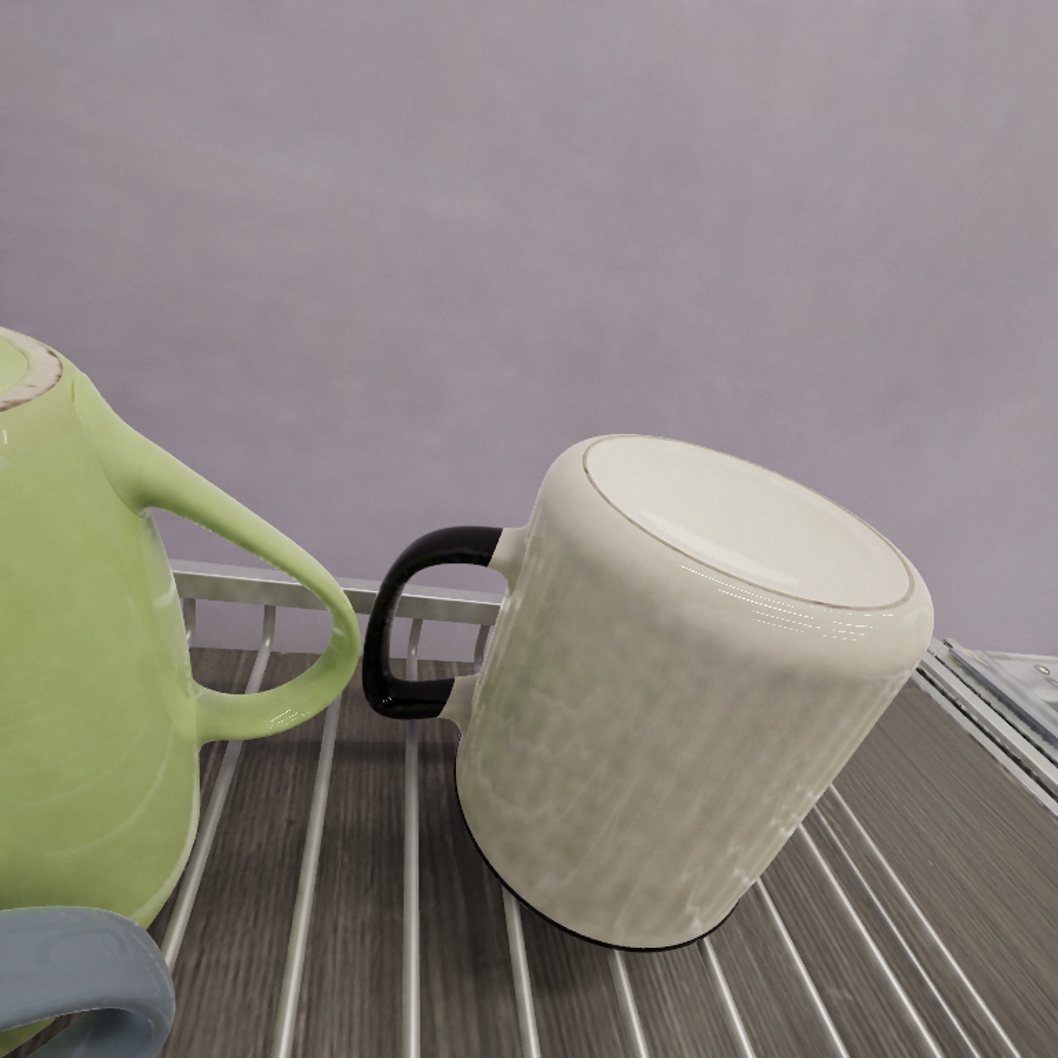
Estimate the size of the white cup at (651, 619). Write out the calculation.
Actual size ≈ 12.0 cm
Opposite edges: (476, 851), (767, 468)
Size in pixels = √((767 - 476)² + (851 - 468)²) = 481 px
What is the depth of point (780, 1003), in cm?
17.3
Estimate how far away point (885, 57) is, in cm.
22.4
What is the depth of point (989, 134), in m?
0.247
